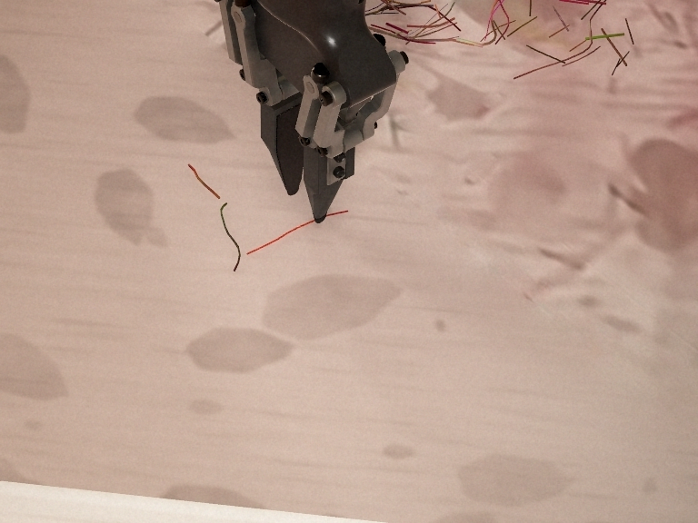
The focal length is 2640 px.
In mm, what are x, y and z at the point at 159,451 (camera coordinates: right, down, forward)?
(-81, 81, 1122)

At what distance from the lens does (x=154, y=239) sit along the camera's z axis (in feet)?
3.94

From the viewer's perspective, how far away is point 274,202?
3.991 feet

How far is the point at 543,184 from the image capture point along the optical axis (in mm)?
1226

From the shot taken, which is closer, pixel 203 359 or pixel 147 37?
pixel 203 359

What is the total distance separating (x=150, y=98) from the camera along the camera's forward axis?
1.26 metres

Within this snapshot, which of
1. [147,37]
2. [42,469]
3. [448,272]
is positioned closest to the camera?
[42,469]

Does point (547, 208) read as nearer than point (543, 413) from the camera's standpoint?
No

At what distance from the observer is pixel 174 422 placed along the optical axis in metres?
1.13

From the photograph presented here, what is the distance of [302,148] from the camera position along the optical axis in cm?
118.8

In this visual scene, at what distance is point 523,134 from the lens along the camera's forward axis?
4.090ft

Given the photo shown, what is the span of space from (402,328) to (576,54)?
0.633ft

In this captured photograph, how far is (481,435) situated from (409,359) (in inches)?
2.02

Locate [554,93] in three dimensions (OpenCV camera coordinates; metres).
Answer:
(0.099, -0.081, 1.265)

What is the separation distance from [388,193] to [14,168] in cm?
17.5

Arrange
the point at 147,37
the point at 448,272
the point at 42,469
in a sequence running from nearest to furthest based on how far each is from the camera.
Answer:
the point at 42,469 < the point at 448,272 < the point at 147,37

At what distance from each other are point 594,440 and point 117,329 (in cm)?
21.6

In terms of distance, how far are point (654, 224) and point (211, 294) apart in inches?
8.14

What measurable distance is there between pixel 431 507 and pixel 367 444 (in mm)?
42

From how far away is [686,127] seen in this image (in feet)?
4.11

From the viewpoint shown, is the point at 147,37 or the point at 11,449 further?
the point at 147,37

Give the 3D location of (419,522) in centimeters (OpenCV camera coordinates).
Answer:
(2.9, 10.9, 110.0)

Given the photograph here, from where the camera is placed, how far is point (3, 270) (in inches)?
46.73
